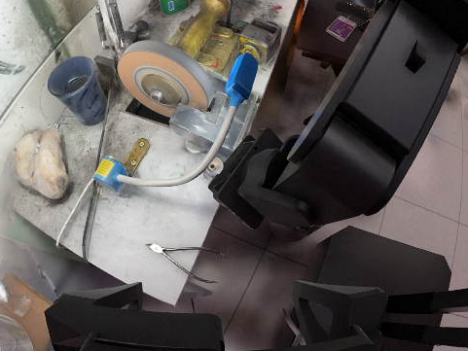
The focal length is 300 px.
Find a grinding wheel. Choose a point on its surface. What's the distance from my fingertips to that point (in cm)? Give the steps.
Where the fingertips would meet: at (218, 293), depth ~ 17.4 cm
Grinding wheel: at (159, 83), depth ~ 39.7 cm
Ahead = object depth - fingertip depth = 39.7 - 17.4 = 22.3 cm
Right of the fingertips ~ -7.3 cm
Down from the fingertips ~ -17.5 cm
Total distance = sqrt(ahead**2 + right**2 + down**2) = sqrt(22.3**2 + (-7.3)**2 + (-17.5)**2) = 29.3 cm
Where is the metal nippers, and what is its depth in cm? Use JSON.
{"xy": [158, 247], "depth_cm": 37.1}
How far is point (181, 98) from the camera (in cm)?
42.3
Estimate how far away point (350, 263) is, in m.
0.936
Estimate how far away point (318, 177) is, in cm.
18.6
